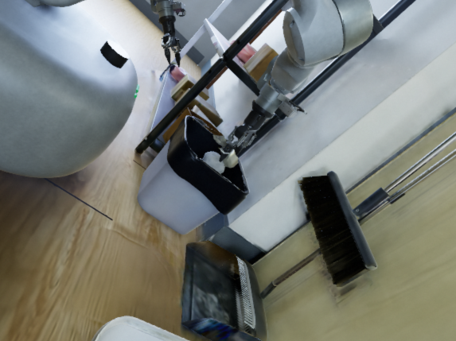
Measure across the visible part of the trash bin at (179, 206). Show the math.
True span ≈ 23.6 cm
Opposite edges: (149, 165), (194, 229)
Apparent span = √((194 − 149)² + (229 − 165)²) = 78 px
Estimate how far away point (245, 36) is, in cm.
89.4
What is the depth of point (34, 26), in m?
0.543
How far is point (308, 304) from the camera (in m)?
0.740
